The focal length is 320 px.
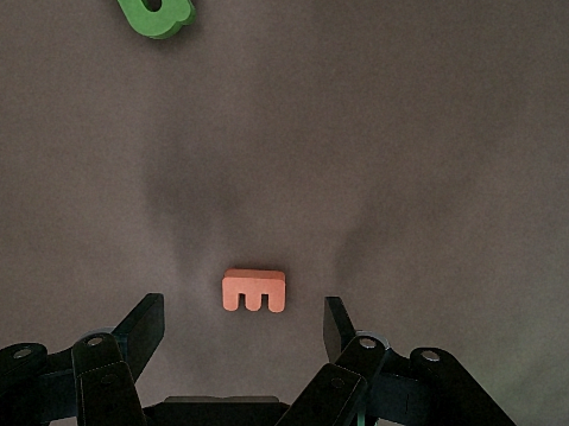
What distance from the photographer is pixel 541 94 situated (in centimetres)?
13.4

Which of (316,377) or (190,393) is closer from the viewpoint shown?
(316,377)

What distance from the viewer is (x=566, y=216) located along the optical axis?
0.16m

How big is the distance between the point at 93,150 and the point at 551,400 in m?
0.30

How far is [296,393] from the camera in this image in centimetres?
19.9

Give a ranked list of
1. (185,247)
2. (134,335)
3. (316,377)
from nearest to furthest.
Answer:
(316,377), (134,335), (185,247)

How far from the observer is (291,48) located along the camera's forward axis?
126 millimetres

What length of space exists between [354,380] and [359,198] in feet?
0.28

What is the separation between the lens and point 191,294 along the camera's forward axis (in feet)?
0.56

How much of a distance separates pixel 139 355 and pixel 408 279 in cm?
13.0

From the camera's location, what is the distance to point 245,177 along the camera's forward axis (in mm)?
146

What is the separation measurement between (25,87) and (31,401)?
0.12 metres

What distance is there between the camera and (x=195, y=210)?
152mm

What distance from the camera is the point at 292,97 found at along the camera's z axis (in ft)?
0.44

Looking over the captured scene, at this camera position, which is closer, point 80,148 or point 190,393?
point 80,148

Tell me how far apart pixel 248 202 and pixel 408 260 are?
0.09 meters

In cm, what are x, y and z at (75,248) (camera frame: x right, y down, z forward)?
(-10.5, 1.8, 15.9)

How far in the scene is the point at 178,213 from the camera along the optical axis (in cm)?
15.2

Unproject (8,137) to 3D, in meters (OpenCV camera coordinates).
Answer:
(-0.121, -0.033, 0.137)

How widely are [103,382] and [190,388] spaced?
13.7 centimetres

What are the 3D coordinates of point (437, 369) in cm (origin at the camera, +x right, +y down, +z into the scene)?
(4.4, 4.6, 9.3)

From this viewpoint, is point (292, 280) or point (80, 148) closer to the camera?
point (80, 148)

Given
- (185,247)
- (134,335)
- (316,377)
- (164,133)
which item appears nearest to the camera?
(316,377)
